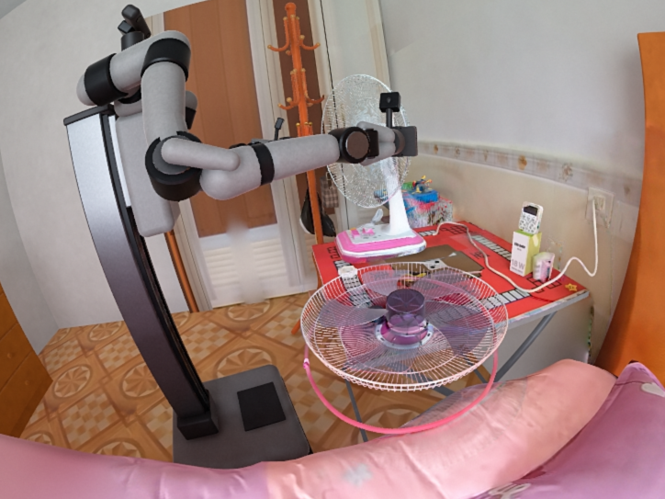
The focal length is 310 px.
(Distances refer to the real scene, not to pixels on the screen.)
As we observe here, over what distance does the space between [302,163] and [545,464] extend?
0.63 m

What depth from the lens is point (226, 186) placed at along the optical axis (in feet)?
1.30

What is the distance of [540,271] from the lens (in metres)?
0.71

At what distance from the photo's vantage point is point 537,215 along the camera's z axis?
0.70 meters

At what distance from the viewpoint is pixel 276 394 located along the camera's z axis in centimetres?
102.4

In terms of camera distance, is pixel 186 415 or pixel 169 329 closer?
pixel 169 329

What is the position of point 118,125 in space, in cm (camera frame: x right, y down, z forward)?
(-45.8, -26.8, 51.2)

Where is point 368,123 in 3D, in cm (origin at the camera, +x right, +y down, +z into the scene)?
(6.8, -23.7, 54.3)

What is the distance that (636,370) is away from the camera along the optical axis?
349 millimetres

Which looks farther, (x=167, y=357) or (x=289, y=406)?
(x=289, y=406)

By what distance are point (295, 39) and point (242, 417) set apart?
1597mm

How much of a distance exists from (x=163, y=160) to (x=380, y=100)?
17.70 inches

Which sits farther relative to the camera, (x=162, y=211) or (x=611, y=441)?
(x=162, y=211)

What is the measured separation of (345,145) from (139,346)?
29.35 inches

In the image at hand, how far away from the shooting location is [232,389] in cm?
106.8

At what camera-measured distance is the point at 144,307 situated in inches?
27.00

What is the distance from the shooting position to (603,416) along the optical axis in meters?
0.32
